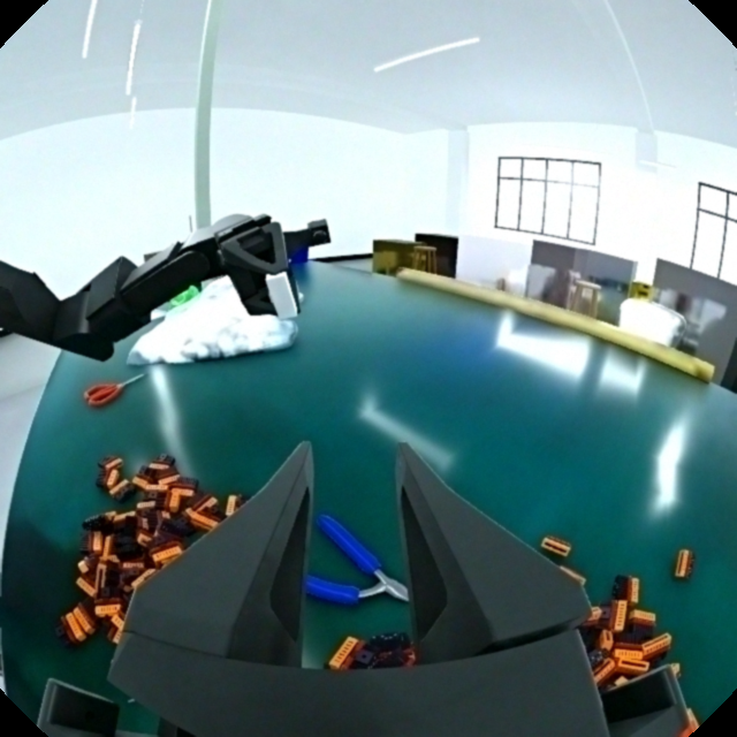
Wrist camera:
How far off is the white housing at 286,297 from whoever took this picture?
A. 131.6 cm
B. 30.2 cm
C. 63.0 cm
B
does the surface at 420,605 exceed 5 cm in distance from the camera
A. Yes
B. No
A
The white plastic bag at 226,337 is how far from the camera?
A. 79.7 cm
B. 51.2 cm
A
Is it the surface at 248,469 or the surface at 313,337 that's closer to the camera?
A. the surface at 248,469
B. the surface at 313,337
A
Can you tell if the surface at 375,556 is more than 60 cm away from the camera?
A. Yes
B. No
B
